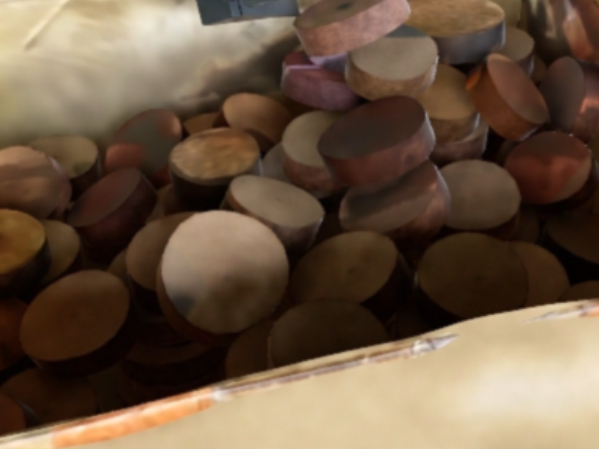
**Distance of the wooden disc at pixel (389, 5) from the lens? Measure in centimetres.**
57.8 centimetres

**Distance of the surface at (398, 75) from the lens? Measure in centimetres.**
58.3 centimetres

**Distance of the surface at (502, 319) from the lens? Measure in centimetres.**
39.2 centimetres

